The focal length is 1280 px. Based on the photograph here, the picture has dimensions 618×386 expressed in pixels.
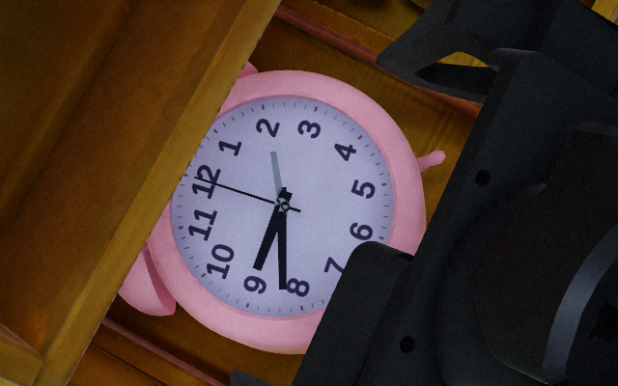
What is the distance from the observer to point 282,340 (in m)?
0.401

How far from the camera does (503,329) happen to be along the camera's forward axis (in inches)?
9.74

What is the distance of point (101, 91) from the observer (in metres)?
0.282

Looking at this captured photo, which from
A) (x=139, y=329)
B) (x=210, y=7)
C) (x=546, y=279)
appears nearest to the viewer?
(x=546, y=279)

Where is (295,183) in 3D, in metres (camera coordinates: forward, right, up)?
(0.413, -0.004, 0.003)

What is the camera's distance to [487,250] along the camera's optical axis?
0.271 meters

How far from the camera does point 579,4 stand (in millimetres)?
314

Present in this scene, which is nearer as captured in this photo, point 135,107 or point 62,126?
point 135,107

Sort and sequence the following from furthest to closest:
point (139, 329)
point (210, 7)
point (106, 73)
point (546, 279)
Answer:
1. point (139, 329)
2. point (106, 73)
3. point (210, 7)
4. point (546, 279)

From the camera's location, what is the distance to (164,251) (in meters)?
0.409

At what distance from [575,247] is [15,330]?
112mm

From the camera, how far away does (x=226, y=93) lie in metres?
0.255

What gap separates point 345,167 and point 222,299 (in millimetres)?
58

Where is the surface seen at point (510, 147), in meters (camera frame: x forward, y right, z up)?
(0.283, 0.044, 0.010)

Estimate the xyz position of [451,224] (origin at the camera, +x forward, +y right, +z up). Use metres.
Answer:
(0.279, 0.031, -0.007)

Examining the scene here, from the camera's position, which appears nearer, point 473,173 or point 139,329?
point 473,173

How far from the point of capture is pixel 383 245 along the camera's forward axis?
11.73 inches

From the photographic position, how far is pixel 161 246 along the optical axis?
40.9 cm

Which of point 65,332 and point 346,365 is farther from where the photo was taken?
point 346,365

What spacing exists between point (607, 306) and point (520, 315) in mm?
16

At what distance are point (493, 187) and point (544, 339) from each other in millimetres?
54

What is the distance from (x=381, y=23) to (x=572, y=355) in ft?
0.823

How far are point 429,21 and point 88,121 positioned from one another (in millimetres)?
96
